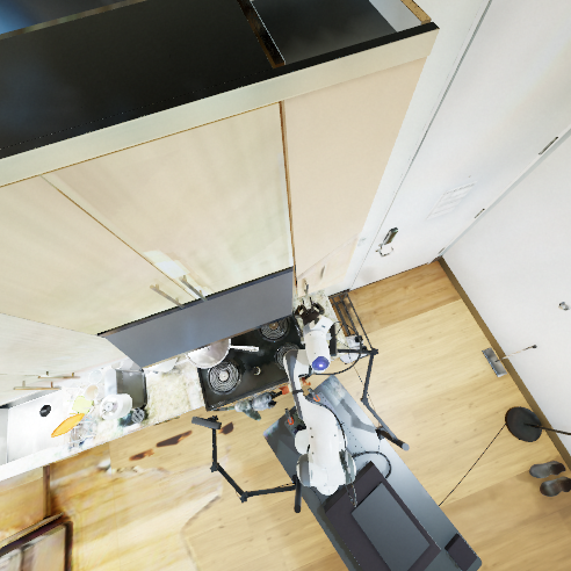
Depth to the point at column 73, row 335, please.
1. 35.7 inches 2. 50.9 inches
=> 1.
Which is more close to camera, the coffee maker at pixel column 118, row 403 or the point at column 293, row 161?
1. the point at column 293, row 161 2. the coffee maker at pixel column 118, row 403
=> 1.
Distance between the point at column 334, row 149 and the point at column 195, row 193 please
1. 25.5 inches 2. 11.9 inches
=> 2.
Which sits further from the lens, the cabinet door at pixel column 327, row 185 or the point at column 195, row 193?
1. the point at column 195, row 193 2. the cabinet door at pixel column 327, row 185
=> 2.
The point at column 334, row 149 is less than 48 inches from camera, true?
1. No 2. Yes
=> 2.
